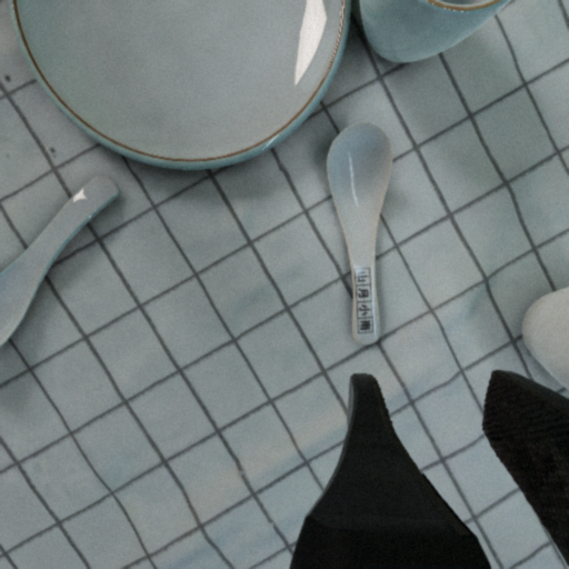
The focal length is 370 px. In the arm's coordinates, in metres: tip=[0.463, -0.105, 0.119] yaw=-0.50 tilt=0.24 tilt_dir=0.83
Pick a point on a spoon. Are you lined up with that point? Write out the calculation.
Spoon: at (361, 186)
Spot straight below the gripper: (347, 324)
Error right in the image: about 0.008 m
Error up in the image: about 0.086 m
Image right, in the arm's axes = (cos(yaw), sin(yaw)) = (cos(-0.50), sin(-0.50)) = (0.878, -0.479)
Image up, in the arm's axes = (-sin(yaw), cos(yaw)) = (0.479, 0.878)
Move = error right * image right + error up * image up = 0.008 * (0.878, -0.479) + 0.086 * (0.479, 0.878) = (0.048, 0.072) m
Target = tip + move = (0.463, -0.105) + (0.048, 0.072) = (0.511, -0.033) m
Length of the move = sqrt(0.048^2 + 0.072^2) = 0.087 m
Lined up (within 0.02 m)? 0.087 >= 0.02, so no
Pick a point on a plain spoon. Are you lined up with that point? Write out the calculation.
Plain spoon: at (37, 266)
Spot straight below the gripper: (347, 324)
Error right in the image: about -0.182 m
Error up in the image: about 0.041 m
Image right, in the arm's axes = (cos(yaw), sin(yaw)) = (cos(-0.50), sin(-0.50)) = (0.878, -0.479)
Image up, in the arm's axes = (-sin(yaw), cos(yaw)) = (0.479, 0.878)
Move = error right * image right + error up * image up = -0.182 * (0.878, -0.479) + 0.041 * (0.479, 0.878) = (-0.140, 0.123) m
Target = tip + move = (0.463, -0.105) + (-0.140, 0.123) = (0.323, 0.018) m
Length of the move = sqrt((-0.140)^2 + 0.123^2) = 0.186 m
Lined up (within 0.02 m)? 0.186 >= 0.02, so no
